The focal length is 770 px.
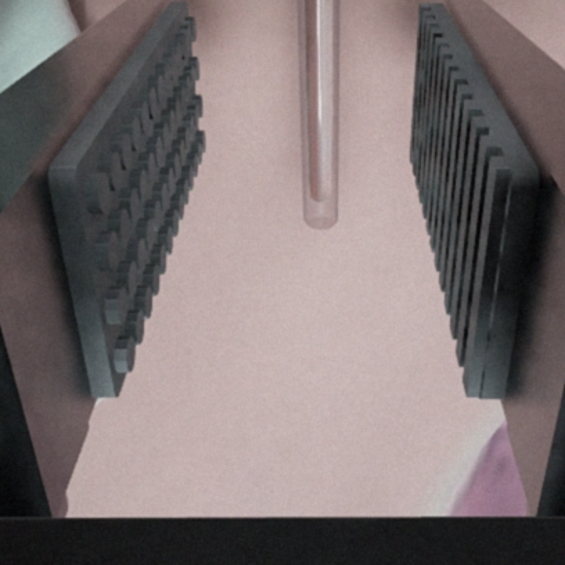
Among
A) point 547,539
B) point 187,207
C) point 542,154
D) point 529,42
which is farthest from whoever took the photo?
point 187,207

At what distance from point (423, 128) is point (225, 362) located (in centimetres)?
9.1

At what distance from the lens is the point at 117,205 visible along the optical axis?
67mm

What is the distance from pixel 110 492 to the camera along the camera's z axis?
0.196m

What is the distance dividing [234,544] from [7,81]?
4.55 inches

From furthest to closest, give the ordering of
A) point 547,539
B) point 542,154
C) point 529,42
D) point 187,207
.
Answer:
point 187,207, point 529,42, point 542,154, point 547,539

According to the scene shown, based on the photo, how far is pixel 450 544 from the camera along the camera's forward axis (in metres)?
0.026

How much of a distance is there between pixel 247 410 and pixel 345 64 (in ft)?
0.275

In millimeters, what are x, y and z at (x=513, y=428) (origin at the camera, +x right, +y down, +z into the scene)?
(19, 12, 62)

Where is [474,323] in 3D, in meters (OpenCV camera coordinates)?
(0.016, 0.003, 0.063)

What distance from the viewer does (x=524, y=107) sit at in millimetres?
62

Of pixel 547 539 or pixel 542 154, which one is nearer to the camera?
pixel 547 539

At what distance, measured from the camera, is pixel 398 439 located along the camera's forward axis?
18.2 cm

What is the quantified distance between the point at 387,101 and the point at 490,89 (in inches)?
2.84

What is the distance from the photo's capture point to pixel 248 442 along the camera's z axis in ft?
0.607

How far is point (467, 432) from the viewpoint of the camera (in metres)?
0.180

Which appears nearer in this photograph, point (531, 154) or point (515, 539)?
point (515, 539)

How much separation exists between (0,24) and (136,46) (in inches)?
1.96

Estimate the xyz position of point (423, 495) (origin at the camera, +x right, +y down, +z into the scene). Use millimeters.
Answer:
(35, 53, 192)

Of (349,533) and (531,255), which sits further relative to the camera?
(531,255)

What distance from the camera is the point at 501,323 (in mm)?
60

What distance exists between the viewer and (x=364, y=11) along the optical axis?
0.131 meters

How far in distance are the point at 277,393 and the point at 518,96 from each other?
4.79 inches
